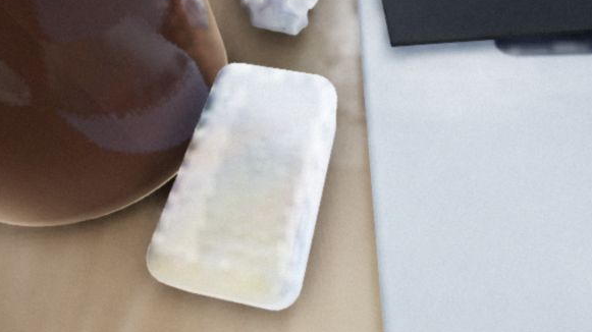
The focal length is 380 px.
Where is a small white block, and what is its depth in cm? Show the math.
Position in the image: (279, 126)
Edges: (218, 298), (269, 67)
Apparent size = √((269 − 218)² + (298 − 67)²) = 237 px
Physical size ≈ 4.4 cm
Depth = focal length × physical size / apparent size = 380 × 4.4 / 237 = 7.1 cm
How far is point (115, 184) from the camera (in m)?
0.076
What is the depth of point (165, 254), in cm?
6.2
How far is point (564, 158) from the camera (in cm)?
8.8
